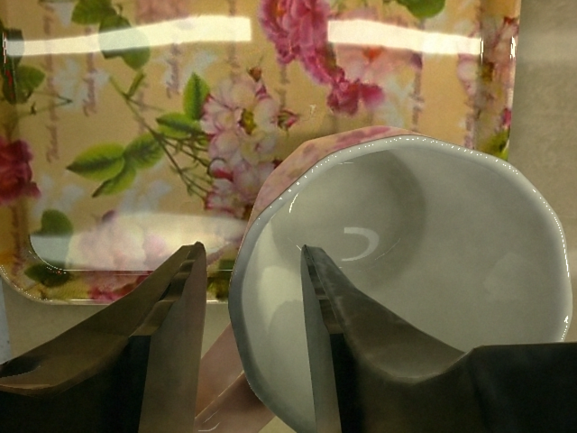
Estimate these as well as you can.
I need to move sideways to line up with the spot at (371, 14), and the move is 4.7cm right.
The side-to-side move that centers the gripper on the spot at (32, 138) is 9.6cm left.
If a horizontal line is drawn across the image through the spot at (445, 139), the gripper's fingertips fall below it.
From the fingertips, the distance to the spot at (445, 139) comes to 12.9cm.
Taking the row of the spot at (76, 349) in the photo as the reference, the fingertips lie above it.
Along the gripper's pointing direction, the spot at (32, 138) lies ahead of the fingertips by 8.9cm.
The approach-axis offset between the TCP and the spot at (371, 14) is 12.0cm.
